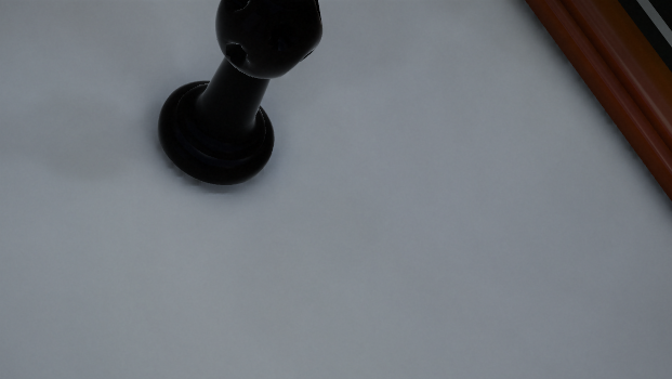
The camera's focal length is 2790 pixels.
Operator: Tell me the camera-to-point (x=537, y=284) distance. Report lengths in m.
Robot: It's roughly 0.707 metres from the lens.
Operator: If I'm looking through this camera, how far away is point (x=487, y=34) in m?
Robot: I'd say 0.754 metres.
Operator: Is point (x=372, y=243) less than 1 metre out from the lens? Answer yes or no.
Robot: Yes
